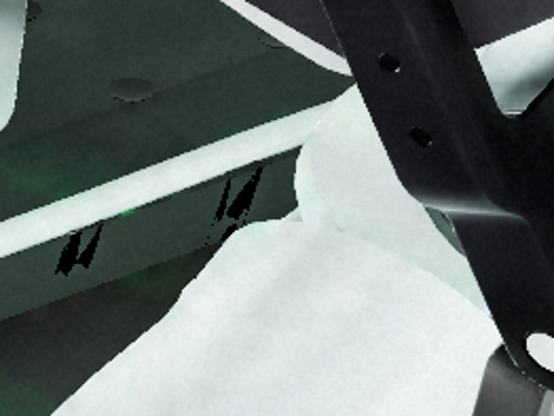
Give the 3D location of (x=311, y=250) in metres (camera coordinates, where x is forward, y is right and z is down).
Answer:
(0.564, 0.004, 0.005)

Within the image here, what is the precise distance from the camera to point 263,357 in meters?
0.550

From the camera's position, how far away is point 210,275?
0.569 metres

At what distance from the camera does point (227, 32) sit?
2.194 feet

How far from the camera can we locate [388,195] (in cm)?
58.3

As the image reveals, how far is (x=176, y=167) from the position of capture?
2.076ft

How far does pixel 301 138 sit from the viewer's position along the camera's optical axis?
0.644m

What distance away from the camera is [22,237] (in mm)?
619

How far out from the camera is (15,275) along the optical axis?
62.1 centimetres

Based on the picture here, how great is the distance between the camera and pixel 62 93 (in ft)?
2.141
